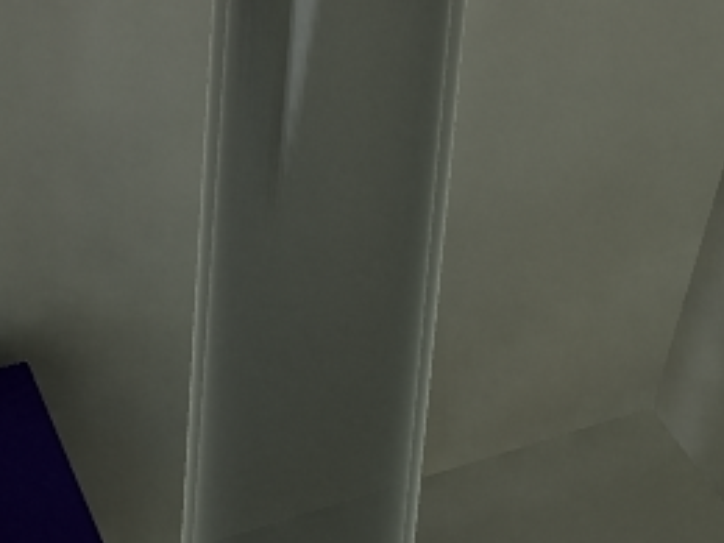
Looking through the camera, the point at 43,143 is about 24.8 cm away.
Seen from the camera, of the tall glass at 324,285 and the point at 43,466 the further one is the point at 43,466.
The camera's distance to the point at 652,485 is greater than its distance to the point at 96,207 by 9.3 cm.
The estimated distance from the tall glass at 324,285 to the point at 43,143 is 6.4 cm.
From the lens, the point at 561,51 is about 28.2 cm away.
